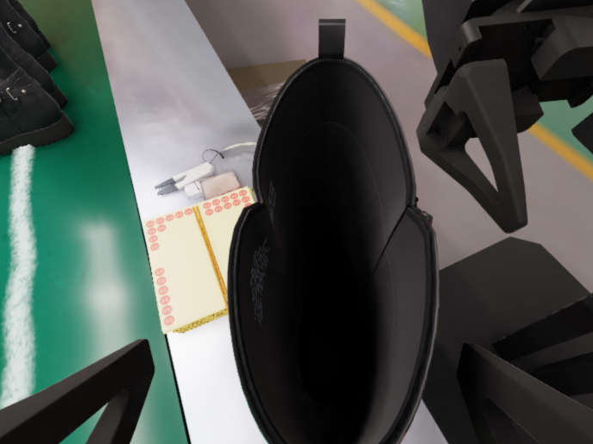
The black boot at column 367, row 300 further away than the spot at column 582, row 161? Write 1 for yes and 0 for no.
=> 0
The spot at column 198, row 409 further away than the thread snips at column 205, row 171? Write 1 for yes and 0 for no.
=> 0
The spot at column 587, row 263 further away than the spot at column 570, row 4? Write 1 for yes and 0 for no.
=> 1
